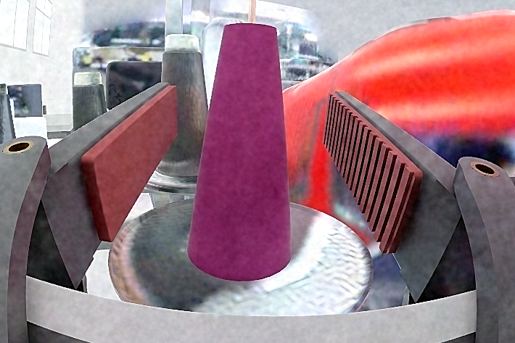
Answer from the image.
Is point x=178, y=169 beyond where the jaws end up after a 20 cm advance along their pointing direction? Return a boolean.
False

Does point x=178, y=169 appear on the right-hand side relative to the gripper? Return a boolean.
False

Can you confirm point x=365, y=72 lies to the right of the end effector? Return a boolean.
True

Point x=355, y=83, left of the hand or right of it?
Right

Please tell me if, in the camera image, the end effector must shift up or down to be aimed at point x=178, y=169.
Down

What is the forward (approach-axis) distance from the jaw tips to point x=365, y=72, in cm?
10.3 cm

